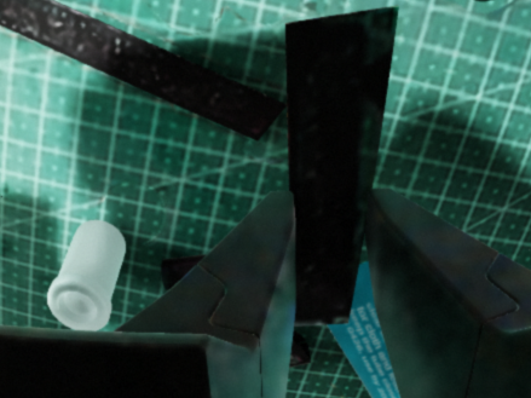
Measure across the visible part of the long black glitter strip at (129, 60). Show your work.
Physical size ≈ 1.2 cm
Endpoints: (120, 81), (139, 38)
Apparent size = √((139 - 120)² + (81 - 38)²) = 47 px
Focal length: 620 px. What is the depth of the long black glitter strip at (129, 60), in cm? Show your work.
Distance from the camera = focal length · physical size / apparent size = 620 · 1.2 / 47 = 15.8 cm
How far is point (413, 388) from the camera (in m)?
0.081
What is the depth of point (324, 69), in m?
0.101
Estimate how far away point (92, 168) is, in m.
0.163
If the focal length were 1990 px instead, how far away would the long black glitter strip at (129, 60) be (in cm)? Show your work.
Distance from the camera = focal length · physical size / apparent size = 1990 · 1.2 / 47 = 50.8 cm
